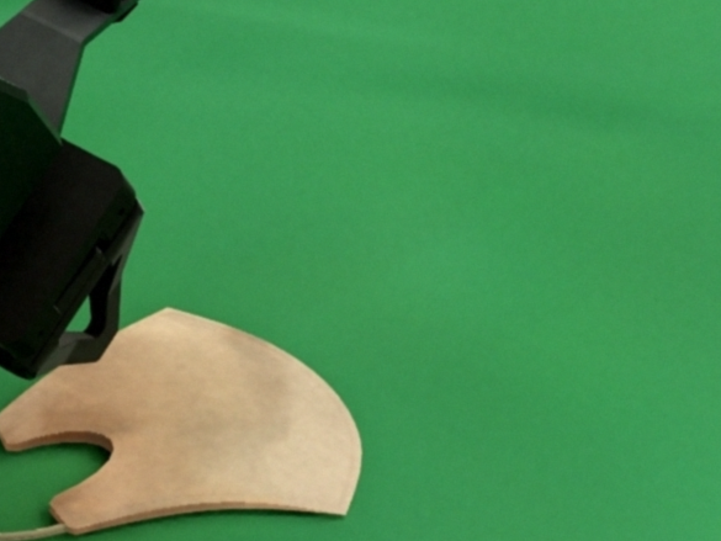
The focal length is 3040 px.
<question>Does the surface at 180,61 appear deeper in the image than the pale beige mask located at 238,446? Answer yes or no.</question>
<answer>Yes.</answer>
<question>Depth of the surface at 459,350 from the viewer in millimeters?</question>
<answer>Approximately 1094 millimeters.</answer>
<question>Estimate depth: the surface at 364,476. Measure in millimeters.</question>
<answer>Approximately 1036 millimeters.</answer>
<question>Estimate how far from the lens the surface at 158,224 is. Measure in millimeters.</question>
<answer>Approximately 1132 millimeters.</answer>
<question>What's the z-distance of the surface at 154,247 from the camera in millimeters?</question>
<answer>Approximately 1122 millimeters.</answer>
